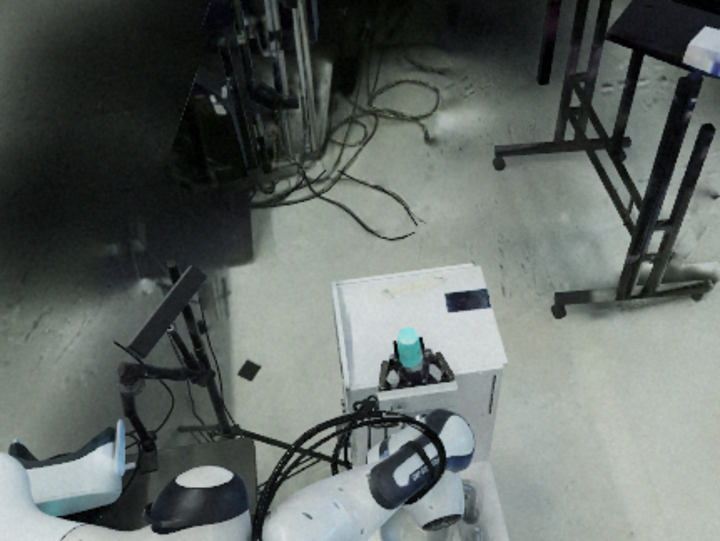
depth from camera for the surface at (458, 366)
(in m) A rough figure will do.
1.6 m.
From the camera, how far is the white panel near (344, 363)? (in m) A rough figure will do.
1.6 m.
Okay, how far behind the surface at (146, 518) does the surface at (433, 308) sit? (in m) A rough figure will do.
0.7 m.
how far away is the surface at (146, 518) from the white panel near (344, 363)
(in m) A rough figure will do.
0.6 m.
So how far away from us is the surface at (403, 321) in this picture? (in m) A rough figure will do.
1.7 m.
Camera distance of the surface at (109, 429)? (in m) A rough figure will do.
1.5 m.
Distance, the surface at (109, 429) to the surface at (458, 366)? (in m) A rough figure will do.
0.6 m.
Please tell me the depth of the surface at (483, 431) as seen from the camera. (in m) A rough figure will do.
1.8 m.
